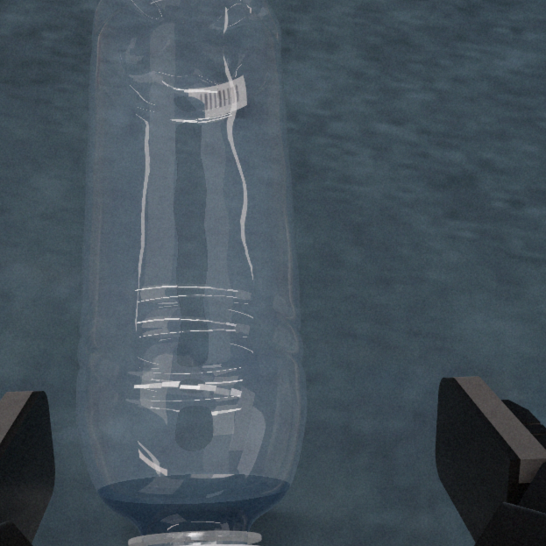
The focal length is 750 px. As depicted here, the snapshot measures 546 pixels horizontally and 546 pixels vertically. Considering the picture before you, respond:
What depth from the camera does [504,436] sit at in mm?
120

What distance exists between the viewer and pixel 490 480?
0.397ft

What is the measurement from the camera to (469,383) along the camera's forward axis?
0.142 metres

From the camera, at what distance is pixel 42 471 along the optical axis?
138 mm

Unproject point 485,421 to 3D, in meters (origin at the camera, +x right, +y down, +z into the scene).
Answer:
(0.036, 0.025, 0.125)

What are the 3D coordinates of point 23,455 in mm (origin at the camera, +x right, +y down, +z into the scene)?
(-43, 31, 126)

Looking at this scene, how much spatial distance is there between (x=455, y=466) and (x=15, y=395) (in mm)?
83

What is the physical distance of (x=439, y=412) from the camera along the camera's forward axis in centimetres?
14.9

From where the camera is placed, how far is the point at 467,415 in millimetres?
132

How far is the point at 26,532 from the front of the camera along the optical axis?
0.126 m

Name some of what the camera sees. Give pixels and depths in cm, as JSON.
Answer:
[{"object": "clear plastic bottle", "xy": [191, 456], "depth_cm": 15.1}]

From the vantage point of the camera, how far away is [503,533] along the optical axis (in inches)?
3.28
